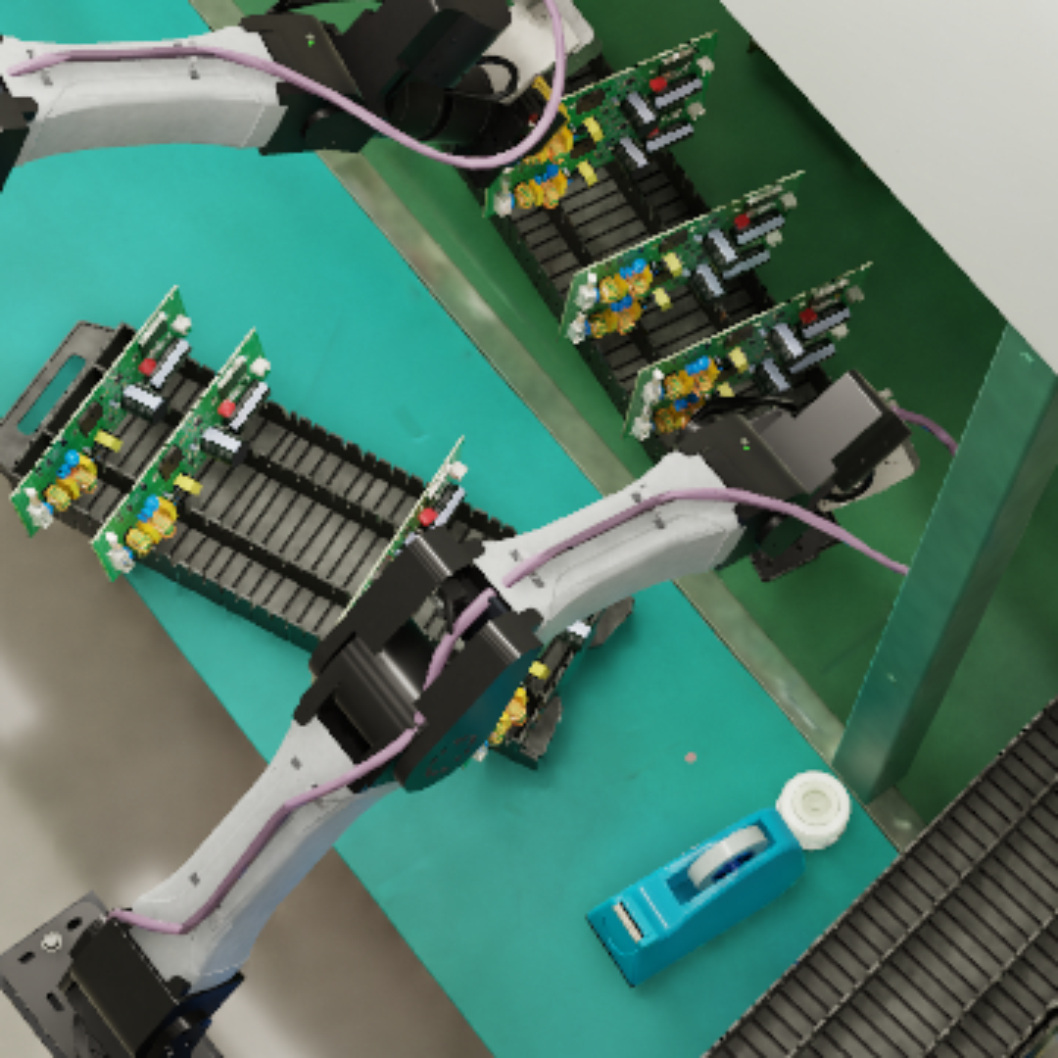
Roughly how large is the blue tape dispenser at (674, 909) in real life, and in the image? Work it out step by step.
True span ≈ 14.6 cm
Edge pixels: (607, 952), (795, 835)
Apparent span = sqrt((795 - 607)^2 + (952 - 835)^2) = 221 px
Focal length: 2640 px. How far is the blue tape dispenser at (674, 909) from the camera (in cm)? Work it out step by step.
Distance = focal length * true span / apparent span = 2640 * 14.6 / 221 = 174.4 cm
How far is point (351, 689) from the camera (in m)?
1.459
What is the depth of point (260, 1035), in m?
2.393
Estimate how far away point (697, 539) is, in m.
1.540
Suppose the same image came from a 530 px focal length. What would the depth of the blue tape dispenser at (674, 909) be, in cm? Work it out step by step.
Distance = focal length * true span / apparent span = 530 * 14.6 / 221 = 35.0 cm
